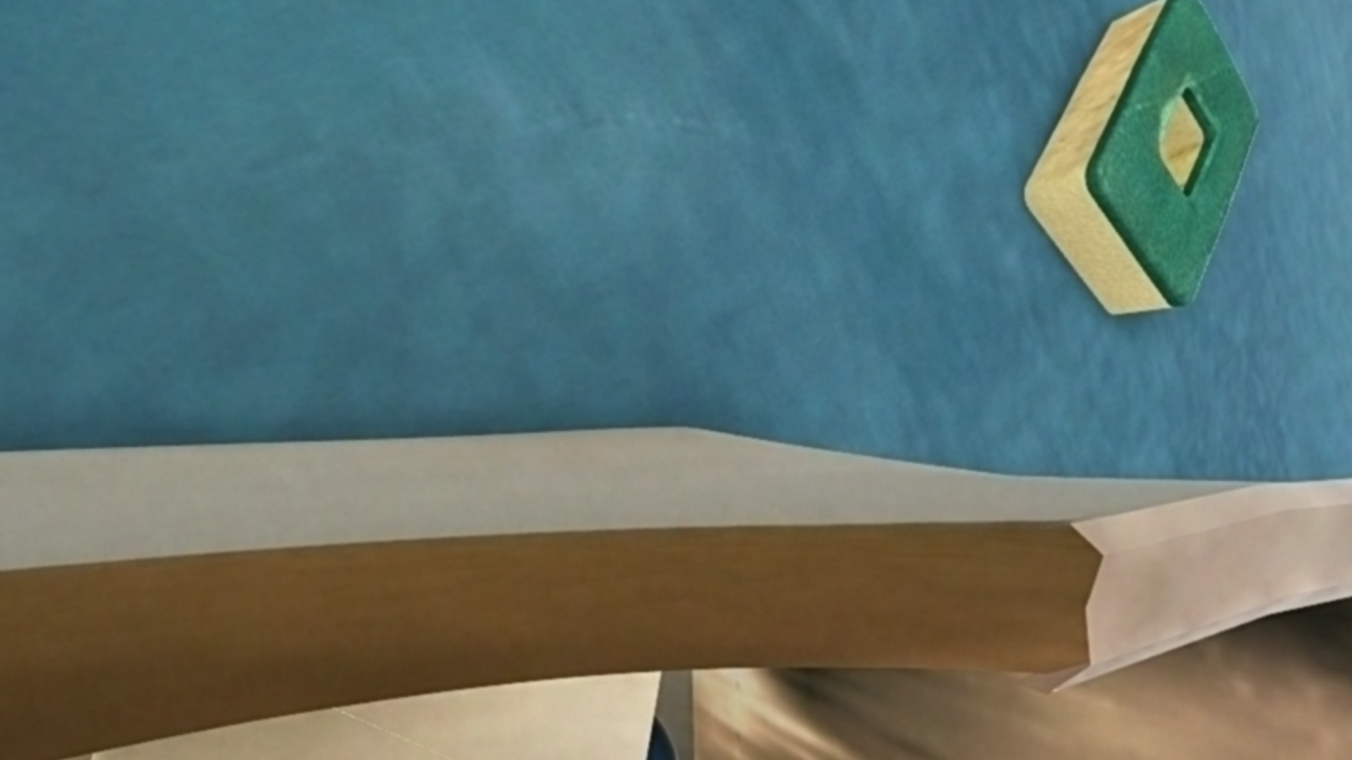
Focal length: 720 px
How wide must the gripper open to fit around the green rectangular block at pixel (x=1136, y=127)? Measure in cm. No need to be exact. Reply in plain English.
The true width of the green rectangular block at pixel (x=1136, y=127) is 8 centimetres.
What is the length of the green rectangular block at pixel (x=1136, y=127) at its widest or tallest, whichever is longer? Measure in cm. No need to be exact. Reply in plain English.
Taking its longest dimension, the green rectangular block at pixel (x=1136, y=127) measures about 11 centimetres.
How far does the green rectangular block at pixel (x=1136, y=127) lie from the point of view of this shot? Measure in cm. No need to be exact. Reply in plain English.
The distance from the camera to the green rectangular block at pixel (x=1136, y=127) is 25 centimetres.
